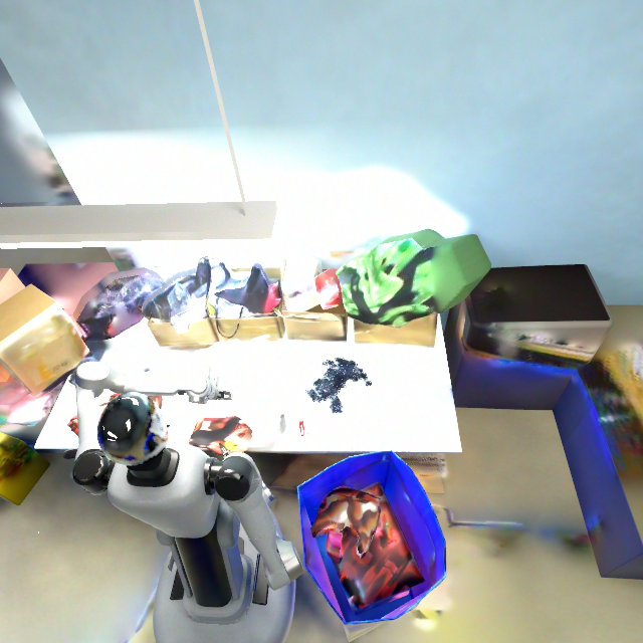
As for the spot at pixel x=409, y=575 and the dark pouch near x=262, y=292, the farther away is the dark pouch near x=262, y=292.
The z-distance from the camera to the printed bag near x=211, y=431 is 1.99 meters.
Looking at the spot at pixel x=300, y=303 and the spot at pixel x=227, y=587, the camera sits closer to the spot at pixel x=227, y=587.
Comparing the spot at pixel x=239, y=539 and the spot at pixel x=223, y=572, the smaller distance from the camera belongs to the spot at pixel x=223, y=572.
